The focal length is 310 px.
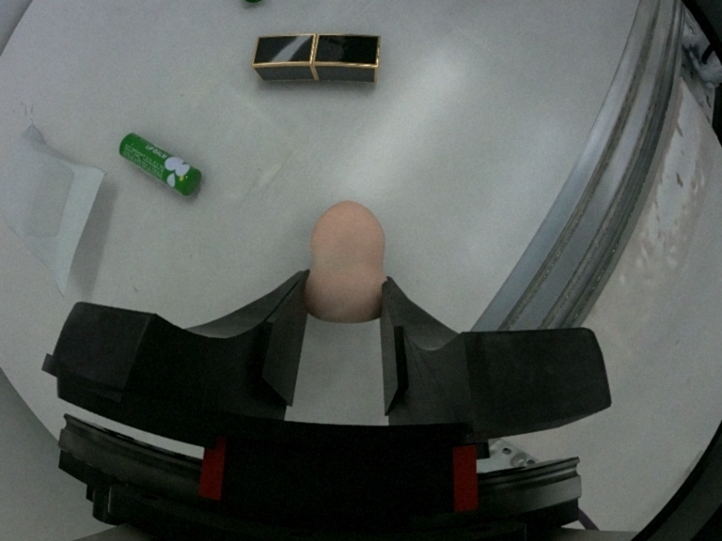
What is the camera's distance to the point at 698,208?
17.1 centimetres

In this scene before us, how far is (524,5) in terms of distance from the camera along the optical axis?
154mm

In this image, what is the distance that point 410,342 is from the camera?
0.077 m

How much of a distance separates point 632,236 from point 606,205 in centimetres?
3.3

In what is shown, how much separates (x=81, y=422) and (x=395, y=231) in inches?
6.78

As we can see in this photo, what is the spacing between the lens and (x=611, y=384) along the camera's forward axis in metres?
0.197

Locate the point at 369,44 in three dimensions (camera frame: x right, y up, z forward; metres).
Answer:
(0.005, 0.127, 0.143)

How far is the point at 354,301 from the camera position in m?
0.123

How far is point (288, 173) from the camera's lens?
0.178 metres

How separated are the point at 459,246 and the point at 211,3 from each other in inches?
10.27

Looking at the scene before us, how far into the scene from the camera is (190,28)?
159 millimetres

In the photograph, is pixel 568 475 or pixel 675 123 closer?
pixel 568 475

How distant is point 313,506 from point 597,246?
0.266 meters

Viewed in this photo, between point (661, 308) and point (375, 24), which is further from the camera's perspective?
point (661, 308)

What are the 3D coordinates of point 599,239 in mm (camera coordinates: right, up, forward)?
(198, 25, 204)

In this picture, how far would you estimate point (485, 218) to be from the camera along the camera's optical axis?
0.181 m

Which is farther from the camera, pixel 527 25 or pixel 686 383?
pixel 686 383
